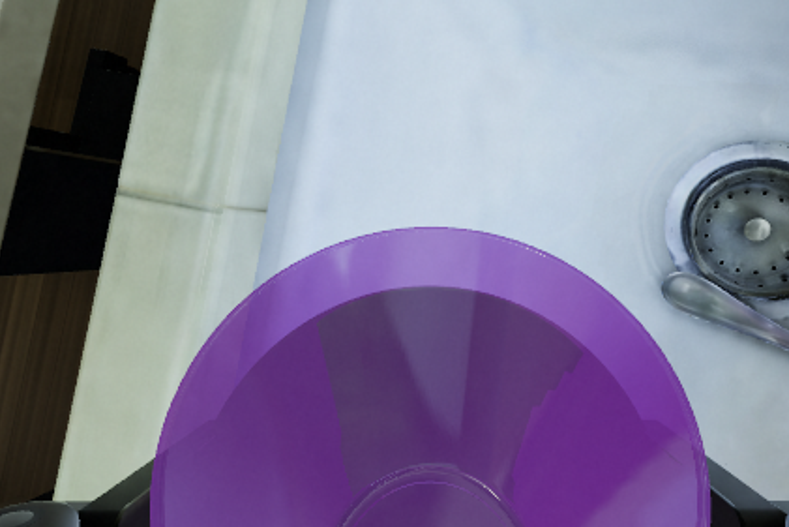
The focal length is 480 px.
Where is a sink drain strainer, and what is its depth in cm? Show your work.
Pixel: (767, 225)
Endpoints: (762, 166), (762, 297)
Size in pixels = 297 - 166 = 131 px
True size: about 8.3 cm
Depth = focal length * true size / size in pixels = 480 * 8.3 / 131 = 30.4 cm
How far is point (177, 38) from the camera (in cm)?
20.7
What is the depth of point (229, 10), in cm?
20.5
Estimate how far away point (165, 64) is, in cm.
20.6
